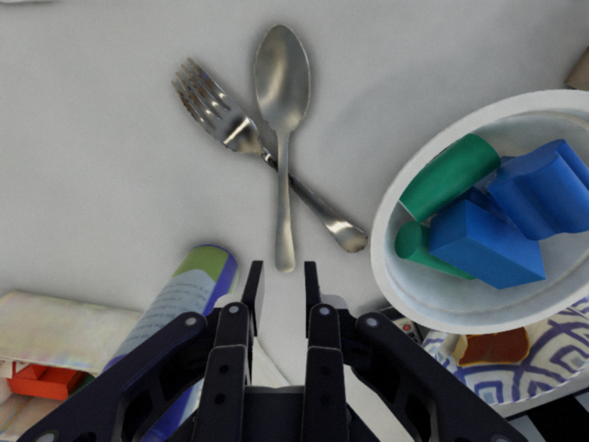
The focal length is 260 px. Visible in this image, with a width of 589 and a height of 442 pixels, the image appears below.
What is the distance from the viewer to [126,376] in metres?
0.083

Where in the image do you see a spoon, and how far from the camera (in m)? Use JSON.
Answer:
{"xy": [284, 102], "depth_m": 0.176}

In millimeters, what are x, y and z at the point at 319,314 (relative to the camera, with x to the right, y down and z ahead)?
(10, 38, 108)

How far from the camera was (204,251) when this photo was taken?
21.3cm

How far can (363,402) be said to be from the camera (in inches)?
12.61

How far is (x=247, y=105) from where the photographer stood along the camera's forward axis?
0.180 meters

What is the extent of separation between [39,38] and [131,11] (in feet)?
0.210

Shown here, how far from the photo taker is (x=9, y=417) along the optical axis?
0.867 ft

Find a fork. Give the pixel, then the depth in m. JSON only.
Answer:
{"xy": [241, 140], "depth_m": 0.175}

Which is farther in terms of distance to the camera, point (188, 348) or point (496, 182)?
point (496, 182)

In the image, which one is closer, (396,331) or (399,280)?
(396,331)

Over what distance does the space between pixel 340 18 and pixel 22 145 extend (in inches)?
9.53

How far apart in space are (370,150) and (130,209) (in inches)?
7.76

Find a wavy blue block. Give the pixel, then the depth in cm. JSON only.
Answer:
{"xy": [545, 196], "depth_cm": 13.2}

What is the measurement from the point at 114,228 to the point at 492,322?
0.302 m

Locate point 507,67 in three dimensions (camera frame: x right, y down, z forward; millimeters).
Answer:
(137, -98, 168)

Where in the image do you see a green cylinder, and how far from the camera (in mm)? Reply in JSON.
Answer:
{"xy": [462, 165], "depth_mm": 162}

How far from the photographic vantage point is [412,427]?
0.089m

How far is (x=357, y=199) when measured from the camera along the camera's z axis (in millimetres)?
208

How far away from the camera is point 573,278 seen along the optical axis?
0.562ft

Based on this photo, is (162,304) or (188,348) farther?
(162,304)
